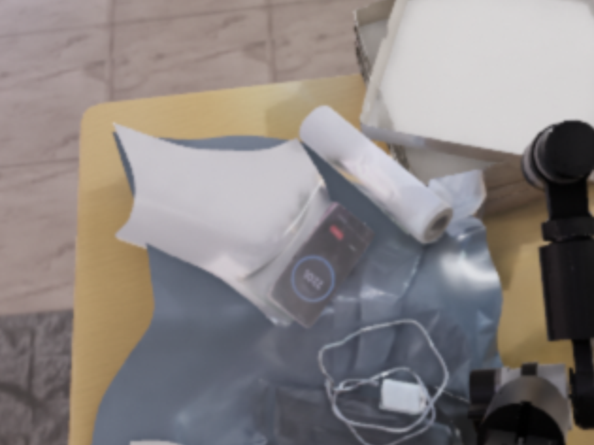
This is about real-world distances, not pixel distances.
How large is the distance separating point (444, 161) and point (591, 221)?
447mm

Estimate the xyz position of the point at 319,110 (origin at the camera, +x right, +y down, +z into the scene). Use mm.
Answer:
(32, -161, 1712)

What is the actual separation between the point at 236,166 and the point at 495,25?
459 mm

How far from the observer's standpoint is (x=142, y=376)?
1.671 m

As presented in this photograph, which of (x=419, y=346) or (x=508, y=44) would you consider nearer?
(x=419, y=346)

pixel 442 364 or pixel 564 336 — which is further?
pixel 442 364

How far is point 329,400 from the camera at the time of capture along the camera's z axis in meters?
1.628

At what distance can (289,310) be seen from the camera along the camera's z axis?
1.605 meters

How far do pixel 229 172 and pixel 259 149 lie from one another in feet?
0.273

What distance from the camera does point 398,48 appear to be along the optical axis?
1831mm

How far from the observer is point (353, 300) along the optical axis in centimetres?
162.6

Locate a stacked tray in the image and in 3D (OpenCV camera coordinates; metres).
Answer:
(430,78), at (0.198, -0.215, 1.797)

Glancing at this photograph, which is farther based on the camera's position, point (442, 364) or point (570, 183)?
point (442, 364)

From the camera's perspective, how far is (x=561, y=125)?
131.9cm

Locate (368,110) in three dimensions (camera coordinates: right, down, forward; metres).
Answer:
(0.104, -0.165, 1.761)

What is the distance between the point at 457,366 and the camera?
5.318ft

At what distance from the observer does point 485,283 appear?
1636mm

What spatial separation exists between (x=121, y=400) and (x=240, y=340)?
19.7 cm
